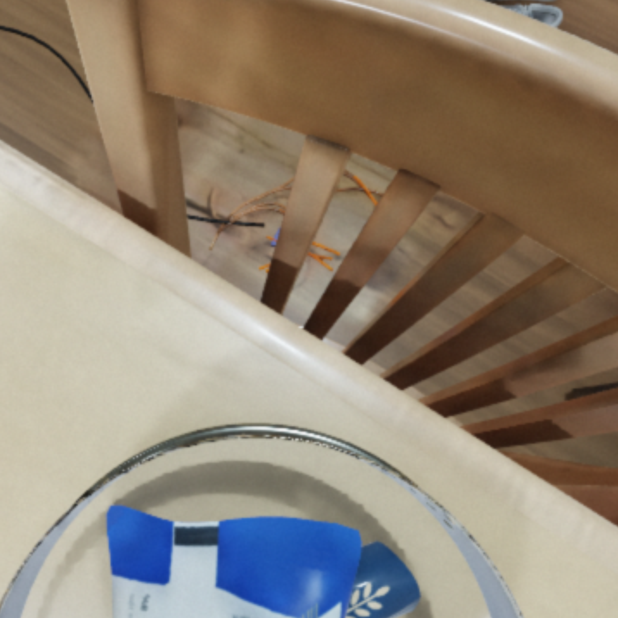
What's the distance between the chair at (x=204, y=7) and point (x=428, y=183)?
12.0 centimeters

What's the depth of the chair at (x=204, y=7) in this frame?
19.4 centimeters

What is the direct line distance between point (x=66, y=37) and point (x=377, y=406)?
132.8 centimeters

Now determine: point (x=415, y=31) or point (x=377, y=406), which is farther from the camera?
point (x=377, y=406)

